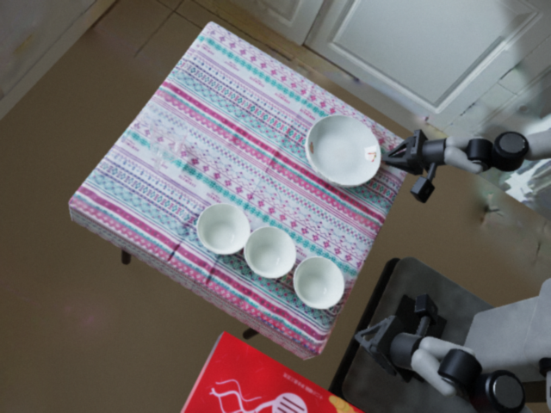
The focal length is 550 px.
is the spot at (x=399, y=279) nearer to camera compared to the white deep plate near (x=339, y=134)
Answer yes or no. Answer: no
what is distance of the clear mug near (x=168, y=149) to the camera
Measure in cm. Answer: 109.5 centimeters
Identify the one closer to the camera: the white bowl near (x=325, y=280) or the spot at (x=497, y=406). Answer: the spot at (x=497, y=406)
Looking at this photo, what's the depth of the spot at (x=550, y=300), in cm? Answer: 109.7 centimeters
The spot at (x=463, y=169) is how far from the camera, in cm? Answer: 112.2 centimeters
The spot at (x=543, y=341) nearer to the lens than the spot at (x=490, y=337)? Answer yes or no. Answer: yes
